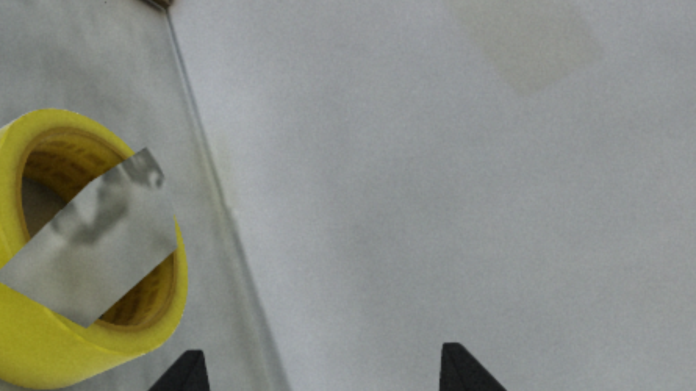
**Question:** Is the tape scrap located at (61, 279) less than 40 centimeters from the camera? (Y/N)
**Answer:** Y.

**Question:** Give me the range from the camera to the surface at (480, 114). No need to be exact. Tell me briefly.
**Answer:** The depth is 33 centimeters.

**Question:** which one is more distant the surface at (143, 107) or the surface at (610, 299)
Tell me briefly.
**Answer:** The more distant is the surface at (143, 107).

**Question:** Pick the farther one: the surface at (546, 246) or the surface at (150, 108). Tell me briefly.
**Answer:** The more distant is the surface at (150, 108).

**Question:** How far back from the lens is the surface at (488, 2)? No need to be exact. Tell me briefly.
**Answer:** The camera is 33 centimeters from the surface at (488, 2).

